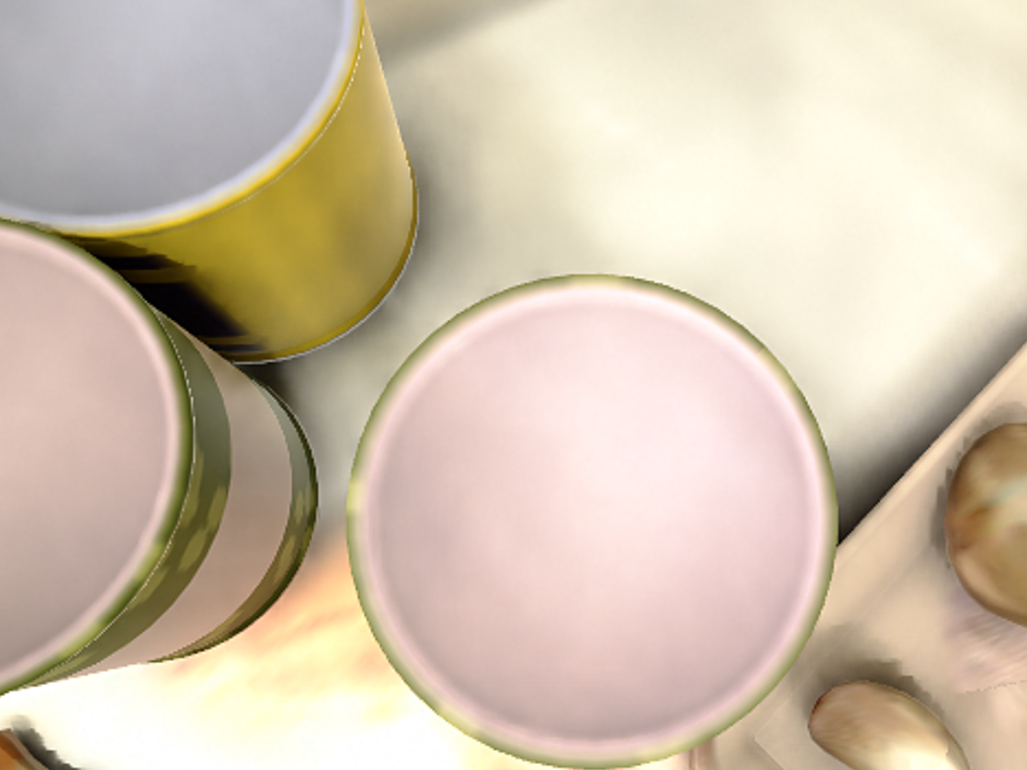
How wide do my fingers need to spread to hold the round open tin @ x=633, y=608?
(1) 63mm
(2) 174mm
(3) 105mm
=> (1)
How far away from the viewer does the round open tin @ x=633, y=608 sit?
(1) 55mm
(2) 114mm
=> (2)
